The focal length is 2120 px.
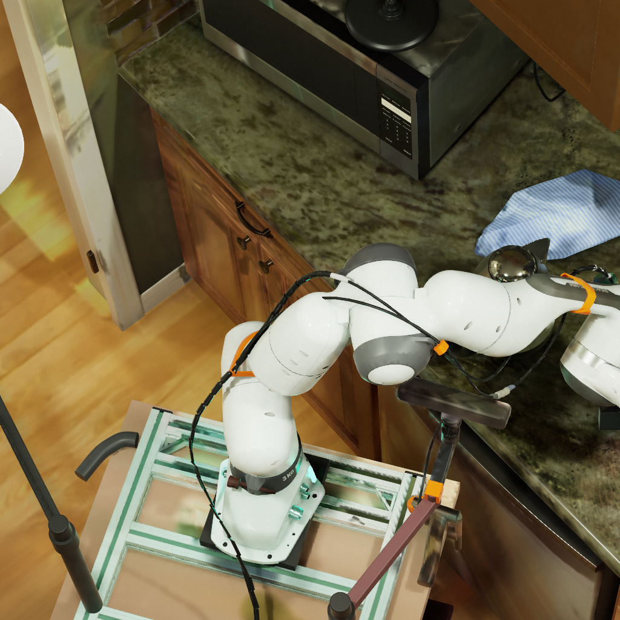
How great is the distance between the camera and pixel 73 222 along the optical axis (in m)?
4.54

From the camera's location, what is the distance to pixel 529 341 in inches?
125.04

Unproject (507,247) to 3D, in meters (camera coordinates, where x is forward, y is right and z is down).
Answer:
(3.499, 0.327, -0.103)

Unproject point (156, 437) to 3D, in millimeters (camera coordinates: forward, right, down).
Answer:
(3732, -270, 225)

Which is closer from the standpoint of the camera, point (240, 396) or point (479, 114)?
point (240, 396)

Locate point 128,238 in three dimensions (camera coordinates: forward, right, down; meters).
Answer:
(4.466, -0.384, -0.151)

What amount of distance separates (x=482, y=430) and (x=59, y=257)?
1.55m

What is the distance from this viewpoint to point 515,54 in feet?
12.57

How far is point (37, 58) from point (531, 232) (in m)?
0.93

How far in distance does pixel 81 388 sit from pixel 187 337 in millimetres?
261

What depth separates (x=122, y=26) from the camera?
3.88 metres

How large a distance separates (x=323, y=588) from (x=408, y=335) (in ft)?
2.24

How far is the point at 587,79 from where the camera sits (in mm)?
3223

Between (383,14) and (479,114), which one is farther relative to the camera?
(479,114)

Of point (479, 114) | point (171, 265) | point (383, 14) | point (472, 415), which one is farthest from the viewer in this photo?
point (171, 265)

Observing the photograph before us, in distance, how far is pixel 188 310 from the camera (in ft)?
15.61

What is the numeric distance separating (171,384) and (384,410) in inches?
31.66

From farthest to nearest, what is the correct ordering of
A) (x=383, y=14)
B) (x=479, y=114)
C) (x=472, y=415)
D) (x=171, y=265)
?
(x=171, y=265), (x=479, y=114), (x=383, y=14), (x=472, y=415)

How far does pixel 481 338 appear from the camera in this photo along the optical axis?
312.2cm

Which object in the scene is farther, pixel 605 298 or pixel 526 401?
pixel 526 401

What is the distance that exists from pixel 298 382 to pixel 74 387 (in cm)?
156.5

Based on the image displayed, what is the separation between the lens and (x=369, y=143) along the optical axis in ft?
12.55

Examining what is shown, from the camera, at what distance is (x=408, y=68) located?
3566mm
